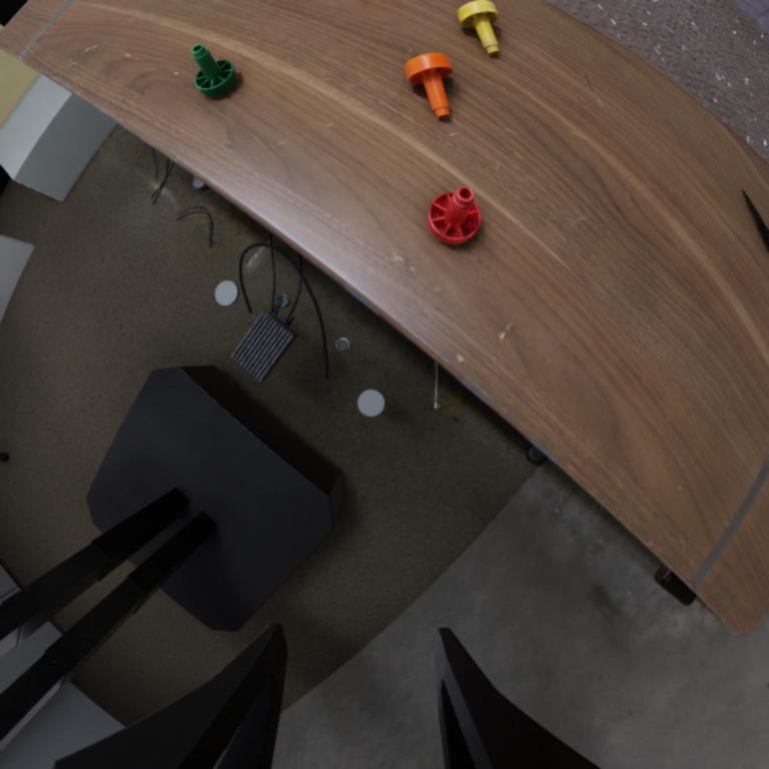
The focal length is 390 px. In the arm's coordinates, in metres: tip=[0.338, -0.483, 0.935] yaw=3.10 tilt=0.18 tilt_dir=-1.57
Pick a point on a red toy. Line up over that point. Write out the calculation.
Red toy: pixel (457, 218)
Where the gripper would land: (384, 385)
Gap right in the picture ≈ 0.049 m
Gap up in the picture ≈ 0.165 m
Picture right, in the arm's axes = (cos(yaw), sin(yaw)) = (cos(3.10), sin(3.10)) = (-0.999, 0.042)
Picture up, in the arm's axes = (-sin(yaw), cos(yaw)) = (-0.042, -0.999)
Move = gap right × picture right + gap up × picture up = 0.049 × (-0.999, 0.042) + 0.165 × (-0.042, -0.999) = (-0.056, -0.163) m
Target = tip + move = (0.338, -0.483) + (-0.056, -0.163) = (0.282, -0.646) m
Length of the move = √((-0.056)² + (-0.163)²) = 0.172 m
Already lined up (within 0.02 m)? 0.172 ≥ 0.02, so no
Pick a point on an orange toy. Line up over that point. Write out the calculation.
Orange toy: pixel (432, 66)
Where the gripper would land: (384, 385)
Gap right in the picture ≈ 0.038 m
Gap up in the picture ≈ 0.285 m
Picture right, in the arm's axes = (cos(yaw), sin(yaw)) = (cos(3.10), sin(3.10)) = (-0.999, 0.042)
Picture up, in the arm's axes = (-sin(yaw), cos(yaw)) = (-0.042, -0.999)
Move = gap right × picture right + gap up × picture up = 0.038 × (-0.999, 0.042) + 0.285 × (-0.042, -0.999) = (-0.050, -0.283) m
Target = tip + move = (0.338, -0.483) + (-0.050, -0.283) = (0.288, -0.766) m
Length of the move = √((-0.050)² + (-0.283)²) = 0.287 m
Already lined up (within 0.02 m)? 0.287 ≥ 0.02, so no
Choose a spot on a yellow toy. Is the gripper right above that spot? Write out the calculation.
Yellow toy: pixel (484, 12)
Where the gripper would land: (384, 385)
Gap right in the picture ≈ 0.084 m
Gap up in the picture ≈ 0.362 m
Picture right, in the arm's axes = (cos(yaw), sin(yaw)) = (cos(3.10), sin(3.10)) = (-0.999, 0.042)
Picture up, in the arm's axes = (-sin(yaw), cos(yaw)) = (-0.042, -0.999)
Move = gap right × picture right + gap up × picture up = 0.084 × (-0.999, 0.042) + 0.362 × (-0.042, -0.999) = (-0.099, -0.358) m
Target = tip + move = (0.338, -0.483) + (-0.099, -0.358) = (0.239, -0.841) m
Length of the move = √((-0.099)² + (-0.358)²) = 0.371 m
Lined up (within 0.02 m)? 0.371 ≥ 0.02, so no
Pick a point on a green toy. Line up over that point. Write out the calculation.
Green toy: pixel (225, 75)
Where the gripper would land: (384, 385)
Gap right in the picture ≈ -0.122 m
Gap up in the picture ≈ 0.312 m
Picture right, in the arm's axes = (cos(yaw), sin(yaw)) = (cos(3.10), sin(3.10)) = (-0.999, 0.042)
Picture up, in the arm's axes = (-sin(yaw), cos(yaw)) = (-0.042, -0.999)
Move = gap right × picture right + gap up × picture up = -0.122 × (-0.999, 0.042) + 0.312 × (-0.042, -0.999) = (0.109, -0.317) m
Target = tip + move = (0.338, -0.483) + (0.109, -0.317) = (0.447, -0.800) m
Length of the move = √(0.109² + (-0.317)²) = 0.335 m
Already lined up (within 0.02 m)? 0.335 ≥ 0.02, so no
